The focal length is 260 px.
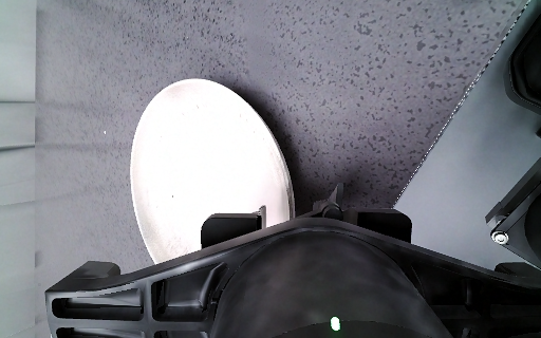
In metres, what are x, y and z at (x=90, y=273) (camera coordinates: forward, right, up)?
(0.086, -0.059, -0.034)

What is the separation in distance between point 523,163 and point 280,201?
851 millimetres

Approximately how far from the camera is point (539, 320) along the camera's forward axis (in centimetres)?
8.0

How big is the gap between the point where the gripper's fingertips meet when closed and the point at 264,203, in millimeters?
42

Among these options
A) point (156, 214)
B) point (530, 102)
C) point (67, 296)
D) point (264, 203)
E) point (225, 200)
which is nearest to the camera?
point (67, 296)

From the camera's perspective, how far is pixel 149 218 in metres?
0.280

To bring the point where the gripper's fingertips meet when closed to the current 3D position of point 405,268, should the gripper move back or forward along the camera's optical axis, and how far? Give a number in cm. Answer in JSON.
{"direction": "back", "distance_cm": 9.2}

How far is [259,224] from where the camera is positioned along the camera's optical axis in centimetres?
10.8

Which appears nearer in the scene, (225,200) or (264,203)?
(264,203)

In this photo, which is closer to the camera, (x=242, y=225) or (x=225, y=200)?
(x=242, y=225)

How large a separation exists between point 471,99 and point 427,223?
1.304 ft

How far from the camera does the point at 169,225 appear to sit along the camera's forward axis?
0.280 m

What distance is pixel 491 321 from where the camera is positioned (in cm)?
7.9

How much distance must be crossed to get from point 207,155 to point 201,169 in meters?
0.016

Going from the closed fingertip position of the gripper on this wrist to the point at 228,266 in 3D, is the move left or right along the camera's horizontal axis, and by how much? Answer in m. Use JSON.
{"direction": "left", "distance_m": 0.024}

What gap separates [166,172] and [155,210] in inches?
1.73

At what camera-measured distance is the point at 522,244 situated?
0.181 meters

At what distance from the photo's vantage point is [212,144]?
0.233 metres

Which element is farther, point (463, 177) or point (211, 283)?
point (463, 177)

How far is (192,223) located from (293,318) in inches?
9.29

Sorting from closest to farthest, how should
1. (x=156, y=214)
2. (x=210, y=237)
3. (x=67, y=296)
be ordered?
(x=67, y=296) < (x=210, y=237) < (x=156, y=214)

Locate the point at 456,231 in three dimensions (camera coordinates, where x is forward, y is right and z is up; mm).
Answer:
(815, 581, -196)

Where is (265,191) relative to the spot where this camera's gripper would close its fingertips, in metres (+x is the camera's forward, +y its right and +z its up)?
(0.036, -0.016, 0.012)

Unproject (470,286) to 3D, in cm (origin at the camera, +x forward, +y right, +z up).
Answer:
(8.1, 6.2, -3.7)

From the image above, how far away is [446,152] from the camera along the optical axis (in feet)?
2.640

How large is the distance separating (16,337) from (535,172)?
3.822 ft

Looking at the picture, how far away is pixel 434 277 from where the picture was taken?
0.270 ft
